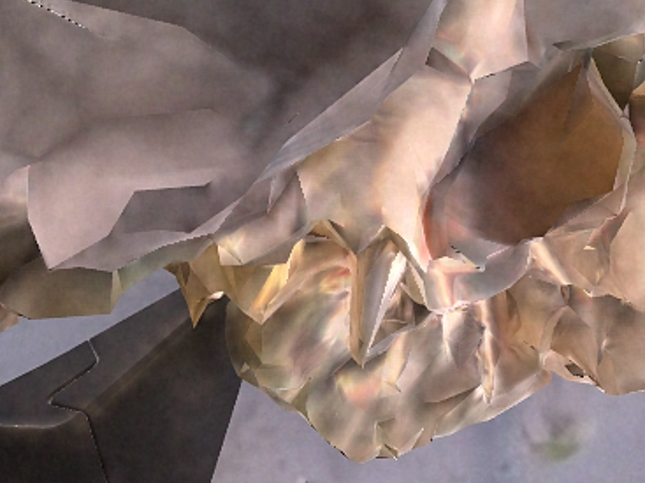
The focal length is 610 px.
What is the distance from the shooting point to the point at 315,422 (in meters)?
0.09

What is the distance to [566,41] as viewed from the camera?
0.04 meters

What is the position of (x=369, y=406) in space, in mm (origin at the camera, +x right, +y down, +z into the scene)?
(8, 25, 94)

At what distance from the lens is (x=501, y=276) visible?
7.9cm

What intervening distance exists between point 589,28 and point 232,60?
0.03m

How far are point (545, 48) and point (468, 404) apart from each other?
69mm

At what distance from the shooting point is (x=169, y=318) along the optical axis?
0.09 m

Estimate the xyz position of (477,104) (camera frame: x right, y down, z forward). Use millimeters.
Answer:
(12, -10, 44)

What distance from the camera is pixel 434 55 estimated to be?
44 mm

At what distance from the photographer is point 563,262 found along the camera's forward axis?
0.275 feet

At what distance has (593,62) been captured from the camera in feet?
0.20

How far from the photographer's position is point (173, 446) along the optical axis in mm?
82

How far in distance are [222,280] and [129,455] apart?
0.02m

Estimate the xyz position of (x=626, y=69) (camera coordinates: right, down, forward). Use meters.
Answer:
(0.031, -0.018, 0.058)

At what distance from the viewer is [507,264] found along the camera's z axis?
7.8 centimetres

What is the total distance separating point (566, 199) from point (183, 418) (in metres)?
0.06

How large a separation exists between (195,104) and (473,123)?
0.02 meters

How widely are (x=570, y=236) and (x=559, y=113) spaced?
0.04 metres
